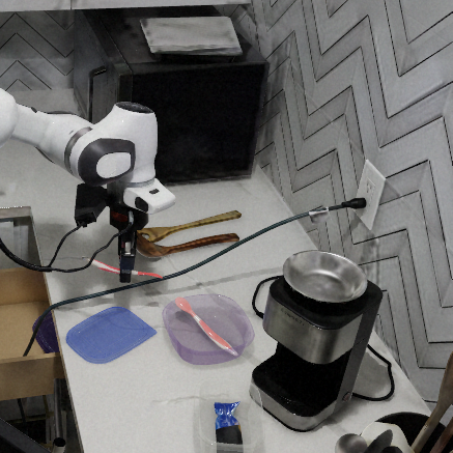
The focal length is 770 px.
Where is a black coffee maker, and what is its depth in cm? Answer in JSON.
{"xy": [294, 395], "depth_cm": 134.7}
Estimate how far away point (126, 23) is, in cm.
200.6
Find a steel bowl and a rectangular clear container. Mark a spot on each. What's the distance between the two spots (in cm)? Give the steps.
Steel bowl: pixel (314, 277), depth ~ 128.8 cm
Rectangular clear container: pixel (246, 407), depth ~ 135.1 cm
Offset in the image plane ~ 25.7 cm
Depth offset = 135.1 - 128.8 = 6.3 cm
Total distance = sqrt(offset in the image plane**2 + depth offset**2) = sqrt(25.7**2 + 6.3**2) = 26.5 cm
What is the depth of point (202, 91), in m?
1.825
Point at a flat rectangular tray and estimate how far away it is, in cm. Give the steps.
Pixel: (198, 31)
Edges: (146, 39), (238, 39)
Size in pixels = 238 - 146 = 92 px
True size ~ 22.6 cm
Distance from the camera = focal length * true size / size in pixels = 770 * 22.6 / 92 = 189.2 cm
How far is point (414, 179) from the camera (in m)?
1.376
